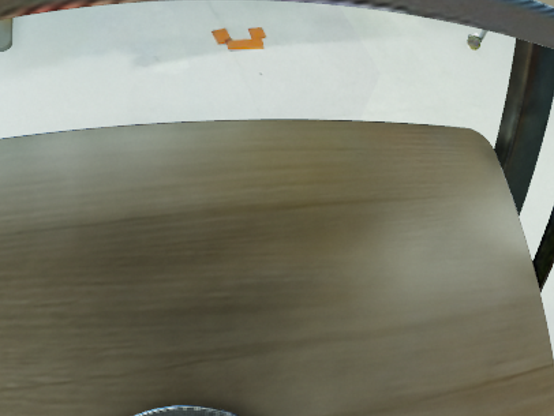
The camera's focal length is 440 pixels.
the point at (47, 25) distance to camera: 1177mm.
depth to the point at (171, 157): 204mm.
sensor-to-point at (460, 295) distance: 204mm.
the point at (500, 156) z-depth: 254mm.
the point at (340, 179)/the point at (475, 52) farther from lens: The point at (475, 52).
